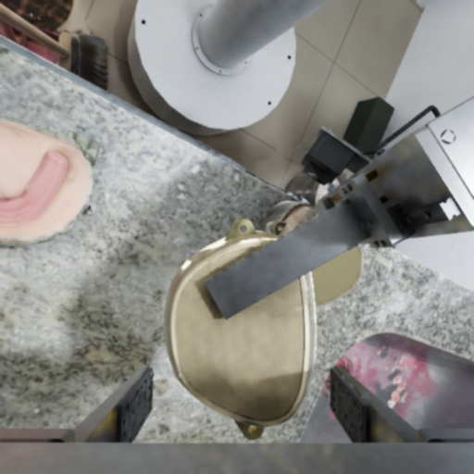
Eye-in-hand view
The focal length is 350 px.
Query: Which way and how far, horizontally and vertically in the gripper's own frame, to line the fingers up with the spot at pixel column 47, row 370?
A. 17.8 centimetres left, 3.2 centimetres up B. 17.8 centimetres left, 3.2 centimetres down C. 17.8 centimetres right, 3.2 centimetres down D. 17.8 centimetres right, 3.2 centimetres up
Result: B. 17.8 centimetres left, 3.2 centimetres down
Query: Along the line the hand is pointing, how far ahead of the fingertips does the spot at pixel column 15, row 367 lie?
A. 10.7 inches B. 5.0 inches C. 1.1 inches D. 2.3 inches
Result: B. 5.0 inches
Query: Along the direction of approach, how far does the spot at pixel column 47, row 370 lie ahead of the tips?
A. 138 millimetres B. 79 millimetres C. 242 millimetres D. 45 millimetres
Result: A. 138 millimetres
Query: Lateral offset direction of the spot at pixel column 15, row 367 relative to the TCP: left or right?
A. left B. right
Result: A. left
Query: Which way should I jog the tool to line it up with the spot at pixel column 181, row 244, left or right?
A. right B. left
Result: B. left
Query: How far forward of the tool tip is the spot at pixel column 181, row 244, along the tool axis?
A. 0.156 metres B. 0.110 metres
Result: A. 0.156 metres
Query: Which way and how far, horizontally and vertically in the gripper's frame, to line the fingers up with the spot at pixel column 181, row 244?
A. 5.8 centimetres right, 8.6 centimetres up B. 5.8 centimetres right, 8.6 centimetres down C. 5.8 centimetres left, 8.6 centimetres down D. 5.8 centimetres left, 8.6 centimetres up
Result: D. 5.8 centimetres left, 8.6 centimetres up
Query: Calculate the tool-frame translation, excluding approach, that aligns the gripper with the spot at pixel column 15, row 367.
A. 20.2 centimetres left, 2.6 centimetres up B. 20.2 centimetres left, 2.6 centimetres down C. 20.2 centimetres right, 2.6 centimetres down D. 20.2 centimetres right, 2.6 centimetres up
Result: B. 20.2 centimetres left, 2.6 centimetres down
